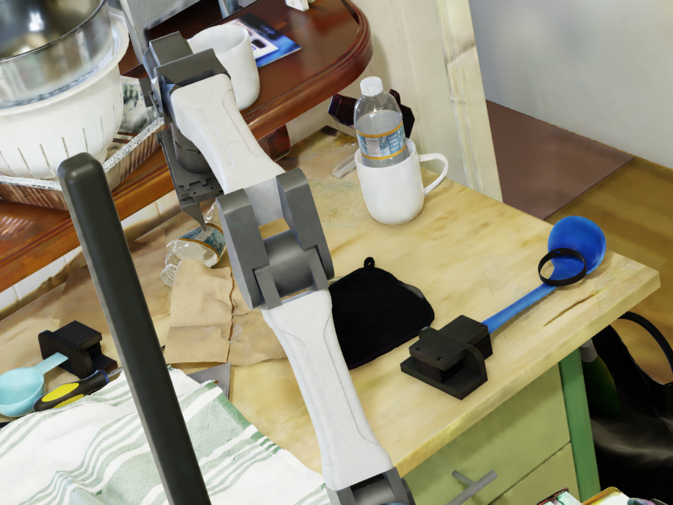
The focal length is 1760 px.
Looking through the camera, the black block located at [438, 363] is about 204 cm away.
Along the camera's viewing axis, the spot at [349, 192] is 246 cm out.
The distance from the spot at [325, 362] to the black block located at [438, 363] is 31 cm.
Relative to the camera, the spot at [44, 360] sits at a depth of 221 cm.
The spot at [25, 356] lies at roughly 229 cm from the camera.
